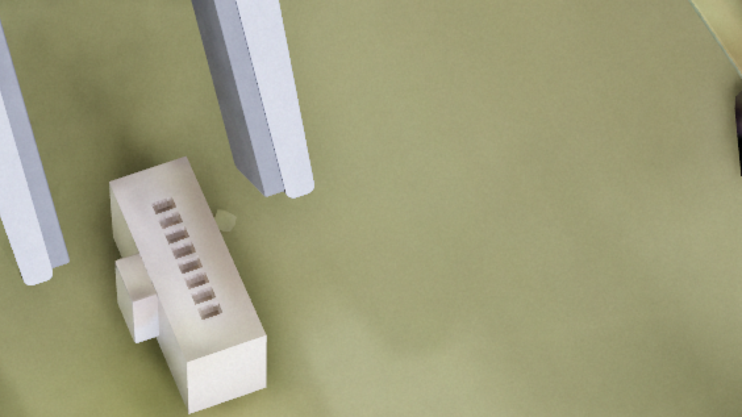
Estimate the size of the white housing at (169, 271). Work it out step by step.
Actual size ≈ 3.7 cm
Opposite edges: (127, 175), (227, 400)
Apparent size = √((227 − 127)² + (400 − 175)²) = 246 px
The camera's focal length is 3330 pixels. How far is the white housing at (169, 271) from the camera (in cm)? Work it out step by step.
Distance = focal length × actual size ÷ apparent size = 3330 × 3.7 ÷ 246 = 50.1 cm
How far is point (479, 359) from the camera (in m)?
0.512
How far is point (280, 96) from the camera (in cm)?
48.3
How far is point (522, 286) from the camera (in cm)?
51.8
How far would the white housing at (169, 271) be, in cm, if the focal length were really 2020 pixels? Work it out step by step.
Distance = focal length × actual size ÷ apparent size = 2020 × 3.7 ÷ 246 = 30.4 cm
